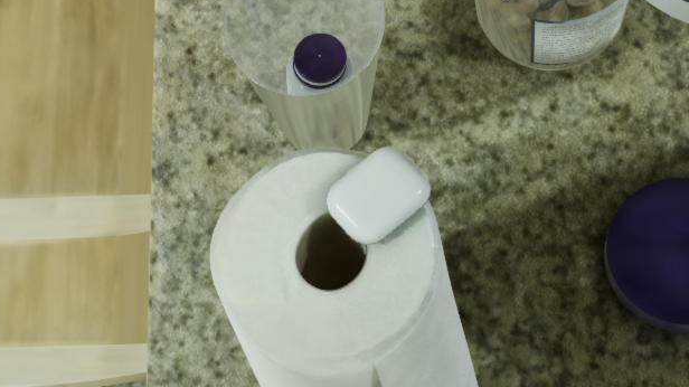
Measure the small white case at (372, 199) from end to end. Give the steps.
Physical span ≈ 6.0 cm
Opposite edges: (340, 226), (416, 163)
Span in pixels = sqrt((416 - 340)^2 + (226 - 163)^2) = 99 px
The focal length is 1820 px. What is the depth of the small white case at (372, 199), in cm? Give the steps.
Distance = focal length * physical span / span in pixels = 1820 * 6.0 / 99 = 110.3 cm
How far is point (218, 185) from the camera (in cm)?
141.9
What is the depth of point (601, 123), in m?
1.404
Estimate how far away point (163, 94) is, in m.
1.455
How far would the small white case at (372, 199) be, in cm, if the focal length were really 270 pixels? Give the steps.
Distance = focal length * physical span / span in pixels = 270 * 6.0 / 99 = 16.4 cm
